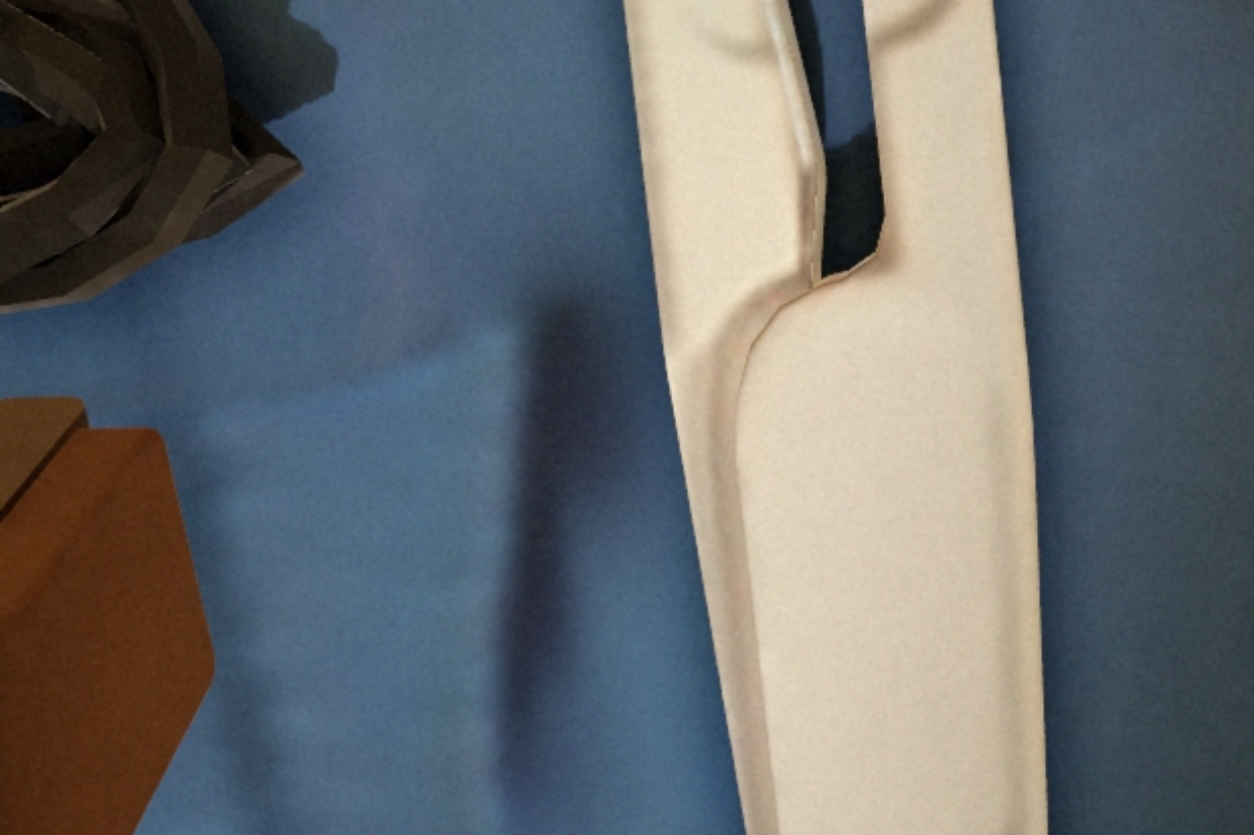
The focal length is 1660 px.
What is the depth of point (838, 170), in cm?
10.6
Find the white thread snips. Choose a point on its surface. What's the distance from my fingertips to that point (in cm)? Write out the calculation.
Where the fingertips would meet: pixel (735, 539), depth ≈ 6.7 cm
White thread snips: pixel (830, 692), depth ≈ 9.9 cm
Ahead = object depth - fingertip depth = 9.9 - 6.7 = 3.2 cm
Right of the fingertips ≈ 0.5 cm
Down from the fingertips ≈ 1.3 cm
Total distance = √(ahead² + right² + down²) = √(3.2² + 0.5² + 1.3²) = 3.5 cm
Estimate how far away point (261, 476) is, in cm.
11.2
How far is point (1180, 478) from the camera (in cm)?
10.5
